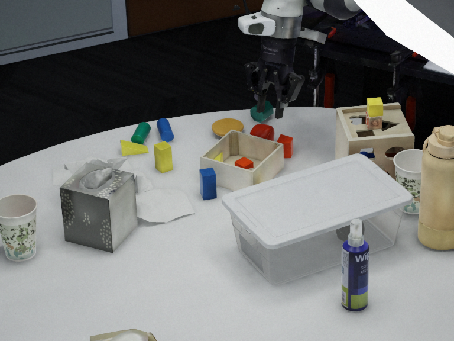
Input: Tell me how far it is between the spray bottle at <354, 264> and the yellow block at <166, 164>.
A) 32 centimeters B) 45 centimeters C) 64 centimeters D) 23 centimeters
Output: C) 64 centimeters
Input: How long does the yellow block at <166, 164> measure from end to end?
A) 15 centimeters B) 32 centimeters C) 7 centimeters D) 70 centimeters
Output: C) 7 centimeters
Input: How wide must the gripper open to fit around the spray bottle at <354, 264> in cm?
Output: 5 centimeters
